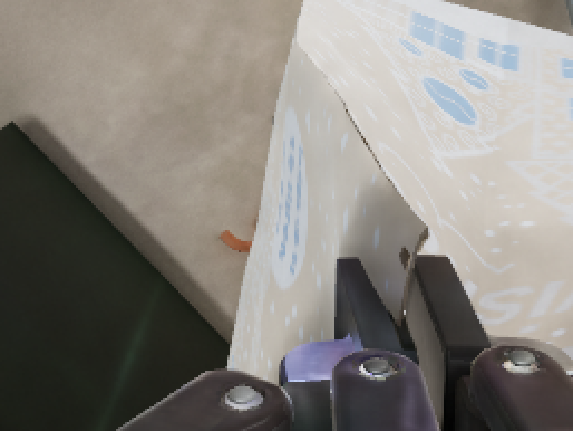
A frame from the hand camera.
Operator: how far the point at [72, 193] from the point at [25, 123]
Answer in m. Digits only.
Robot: 0.137
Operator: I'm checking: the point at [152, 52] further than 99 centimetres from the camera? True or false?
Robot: true
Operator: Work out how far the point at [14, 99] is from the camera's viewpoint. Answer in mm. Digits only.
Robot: 1584
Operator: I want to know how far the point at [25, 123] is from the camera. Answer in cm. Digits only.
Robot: 159.6
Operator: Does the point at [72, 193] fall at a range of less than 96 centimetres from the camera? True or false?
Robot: false
